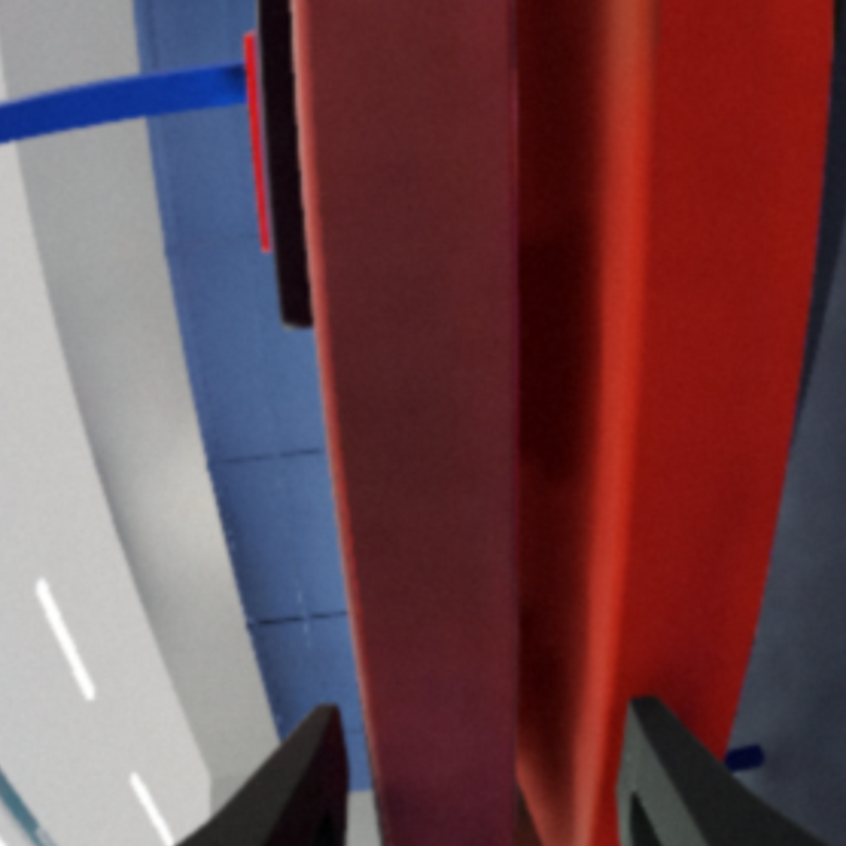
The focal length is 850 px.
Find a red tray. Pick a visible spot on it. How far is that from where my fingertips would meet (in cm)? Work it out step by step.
Where the fingertips would meet: at (479, 726), depth ≈ 11.6 cm
Red tray: at (391, 171), depth ≈ 7.3 cm
Forward = object depth - fingertip depth = 7.3 - 11.6 = -4.3 cm
Right of the fingertips ≈ -0.7 cm
Down from the fingertips ≈ -6.0 cm
Total distance = √(forward² + right² + down²) = √((-4.3)² + (-0.7)² + (-6.0)²) = 7.4 cm
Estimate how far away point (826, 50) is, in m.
0.067
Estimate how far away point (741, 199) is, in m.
0.074
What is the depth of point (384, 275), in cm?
7.8
